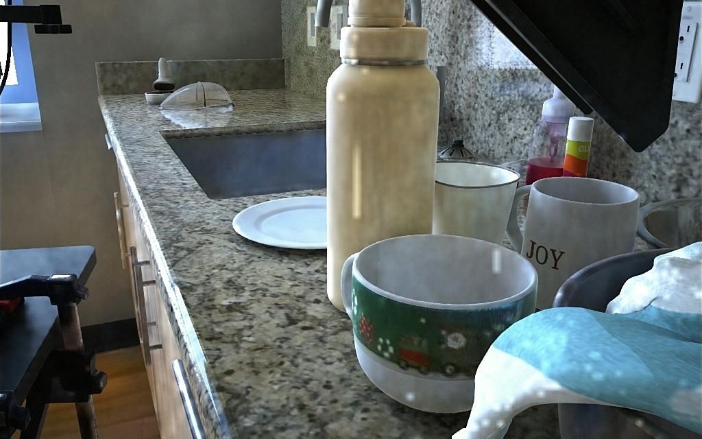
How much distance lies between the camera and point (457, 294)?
46.1 cm

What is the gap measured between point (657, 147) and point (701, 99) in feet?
0.27

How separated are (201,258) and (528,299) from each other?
38.1 centimetres

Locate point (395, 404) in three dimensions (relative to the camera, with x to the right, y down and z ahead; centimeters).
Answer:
(2.9, 12.3, 40.4)

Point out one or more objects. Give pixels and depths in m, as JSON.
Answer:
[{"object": "white plate", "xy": [280, 230], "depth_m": 0.715}, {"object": "small glue stick", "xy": [581, 156], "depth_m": 0.826}, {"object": "clear plastic cover", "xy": [201, 91], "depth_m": 1.607}]

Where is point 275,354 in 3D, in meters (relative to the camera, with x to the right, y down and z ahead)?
(-0.057, 0.102, 0.462)

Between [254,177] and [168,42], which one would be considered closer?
[254,177]

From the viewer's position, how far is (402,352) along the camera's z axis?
0.36 meters

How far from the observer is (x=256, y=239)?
0.66m

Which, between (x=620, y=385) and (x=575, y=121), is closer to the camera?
(x=620, y=385)

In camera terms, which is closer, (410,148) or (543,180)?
(410,148)

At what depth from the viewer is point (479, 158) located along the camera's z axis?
110.2 cm

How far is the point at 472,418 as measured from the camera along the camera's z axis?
0.25 metres

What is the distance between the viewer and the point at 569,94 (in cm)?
27.1

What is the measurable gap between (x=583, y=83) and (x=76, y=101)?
193.6 centimetres

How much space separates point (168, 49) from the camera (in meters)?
1.93

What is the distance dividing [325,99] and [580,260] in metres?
1.37

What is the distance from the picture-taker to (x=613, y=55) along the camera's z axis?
18.9cm
